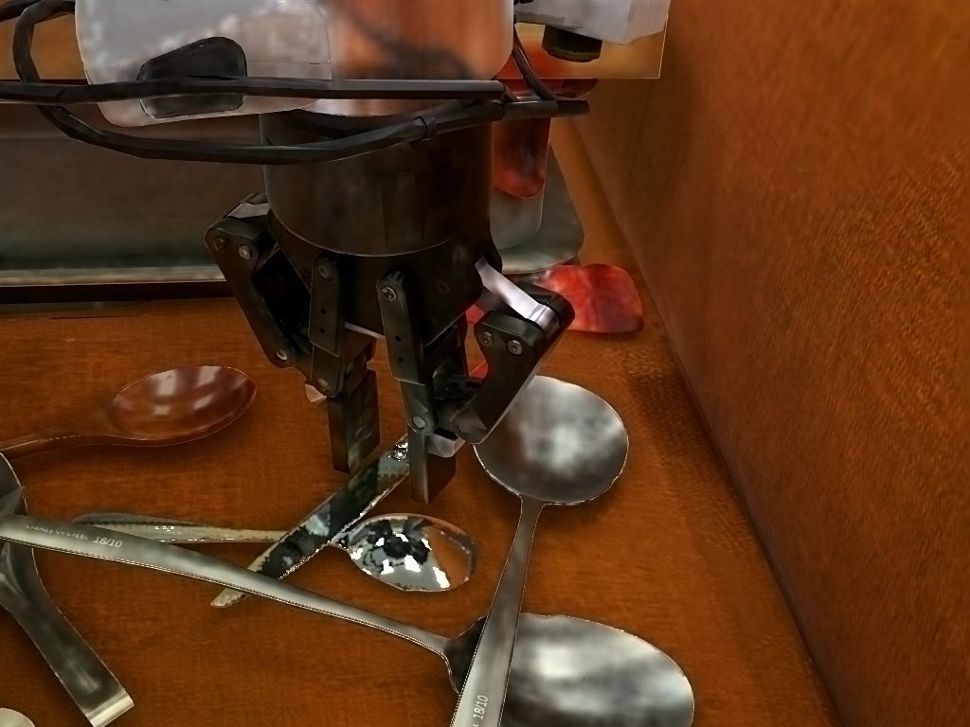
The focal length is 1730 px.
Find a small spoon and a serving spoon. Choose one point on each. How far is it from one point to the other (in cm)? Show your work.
Small spoon: pixel (397, 561), depth ~ 60.6 cm
Serving spoon: pixel (531, 450), depth ~ 67.7 cm
Difference across the image ~ 6.0 cm
Depth difference = 67.7 - 60.6 = 7.1 cm
Total distance = sqrt(difference across the image**2 + depth difference**2) = sqrt(6.0**2 + 7.1**2) = 9.3 cm
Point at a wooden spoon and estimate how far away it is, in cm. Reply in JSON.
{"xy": [136, 419], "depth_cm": 67.1}
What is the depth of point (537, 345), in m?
0.561
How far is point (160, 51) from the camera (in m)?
0.483
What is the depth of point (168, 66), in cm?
48.6
